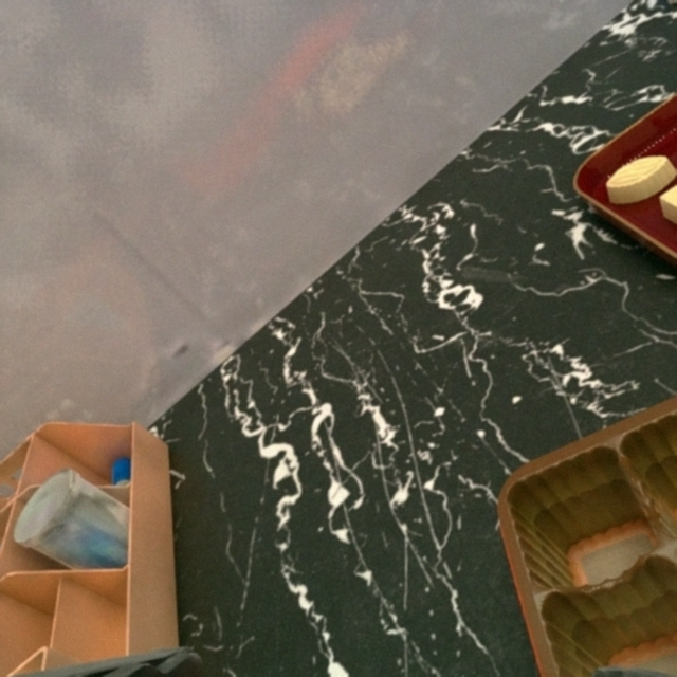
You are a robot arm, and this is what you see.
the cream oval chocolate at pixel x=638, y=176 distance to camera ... 364 mm
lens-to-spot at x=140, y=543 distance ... 407 mm
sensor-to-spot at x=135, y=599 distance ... 364 mm
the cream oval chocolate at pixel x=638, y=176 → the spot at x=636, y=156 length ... 45 mm
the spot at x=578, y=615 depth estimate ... 196 mm
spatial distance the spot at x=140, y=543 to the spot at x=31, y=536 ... 67 mm
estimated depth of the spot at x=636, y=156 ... 399 mm
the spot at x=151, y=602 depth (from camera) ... 374 mm
